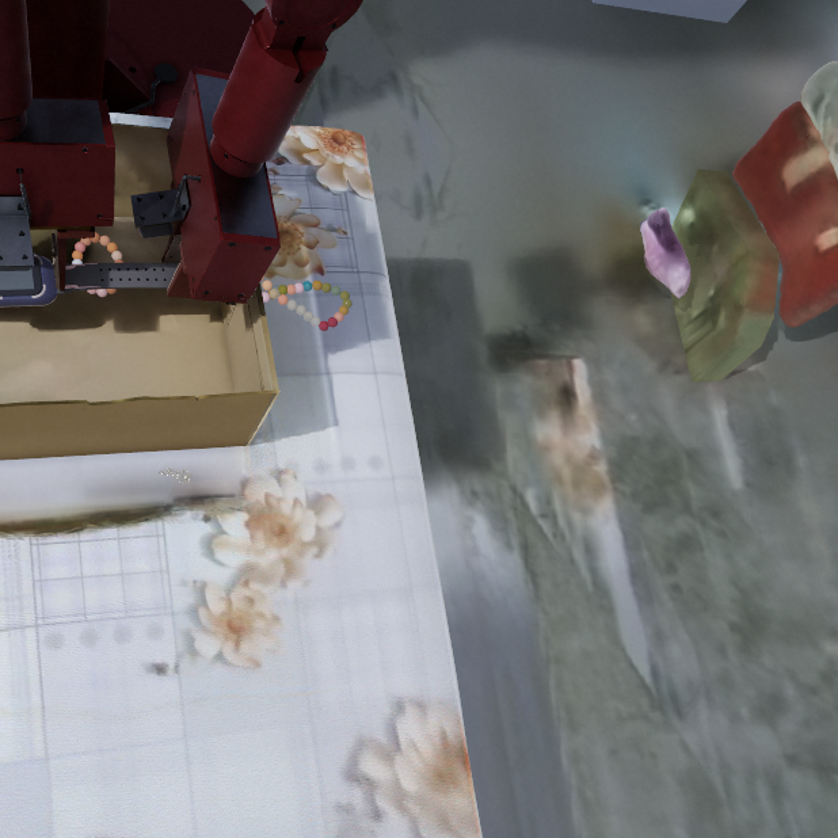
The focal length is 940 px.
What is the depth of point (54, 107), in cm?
61.1
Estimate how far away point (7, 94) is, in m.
0.556
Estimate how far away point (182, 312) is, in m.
0.840
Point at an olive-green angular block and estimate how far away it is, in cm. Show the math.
Position in the image: (738, 244)
Edges: (725, 170), (725, 375)
Size in the image = 375 - 170 = 205 px
Real size ~ 34.6 cm
Distance = focal length * real size / size in the image = 940 * 34.6 / 205 = 158.7 cm
